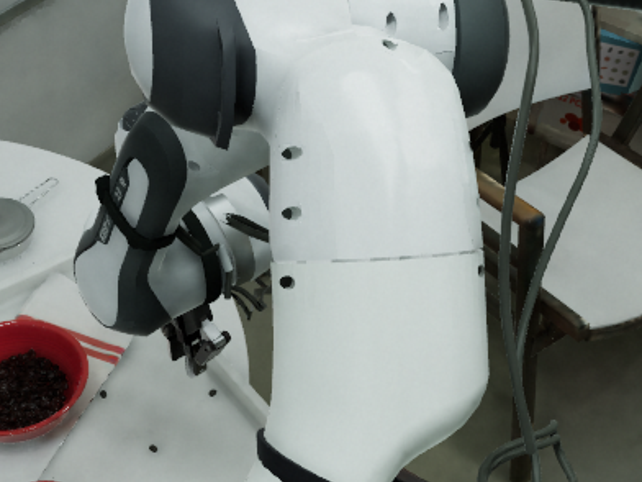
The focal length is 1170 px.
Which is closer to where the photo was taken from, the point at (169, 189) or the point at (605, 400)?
The point at (169, 189).

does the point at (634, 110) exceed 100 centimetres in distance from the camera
Yes.

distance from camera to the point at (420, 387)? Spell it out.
Fifty-six centimetres.

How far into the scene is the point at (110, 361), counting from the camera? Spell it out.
One hundred forty-two centimetres.

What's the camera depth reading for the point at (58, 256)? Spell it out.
One hundred fifty-two centimetres.

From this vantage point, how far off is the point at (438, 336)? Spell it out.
Fifty-six centimetres.

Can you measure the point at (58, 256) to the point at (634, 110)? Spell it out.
One hundred twenty centimetres.

